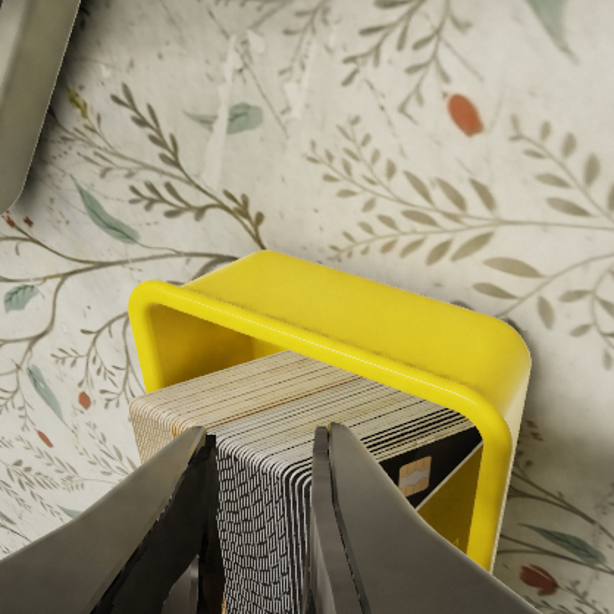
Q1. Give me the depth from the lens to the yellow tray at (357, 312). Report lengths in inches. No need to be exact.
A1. 7 inches

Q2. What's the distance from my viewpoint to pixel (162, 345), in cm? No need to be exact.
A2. 20 centimeters

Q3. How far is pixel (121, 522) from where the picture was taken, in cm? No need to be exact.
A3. 7 centimeters

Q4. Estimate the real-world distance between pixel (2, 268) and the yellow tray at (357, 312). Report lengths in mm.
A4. 168 millimeters

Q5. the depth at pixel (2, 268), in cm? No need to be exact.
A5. 30 centimeters

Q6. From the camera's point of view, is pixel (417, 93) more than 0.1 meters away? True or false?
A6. true

